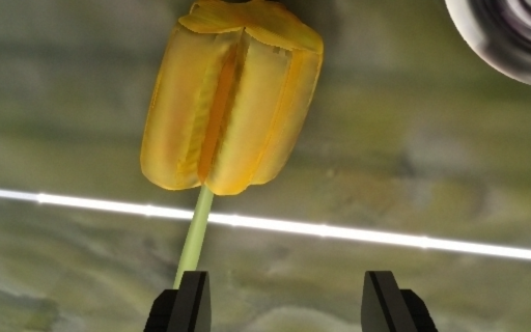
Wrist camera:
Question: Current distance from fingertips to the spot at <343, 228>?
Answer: 9.8 cm

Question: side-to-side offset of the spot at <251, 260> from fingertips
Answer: left 1.4 cm

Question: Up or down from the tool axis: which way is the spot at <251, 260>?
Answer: down

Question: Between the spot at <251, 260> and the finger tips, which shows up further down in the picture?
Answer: the finger tips

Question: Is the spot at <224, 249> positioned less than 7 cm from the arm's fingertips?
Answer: no

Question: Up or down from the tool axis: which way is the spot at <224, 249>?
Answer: down

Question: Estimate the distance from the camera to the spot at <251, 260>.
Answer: 24.6 cm

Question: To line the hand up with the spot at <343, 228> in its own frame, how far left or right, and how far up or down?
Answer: right 3.2 cm; down 2.8 cm

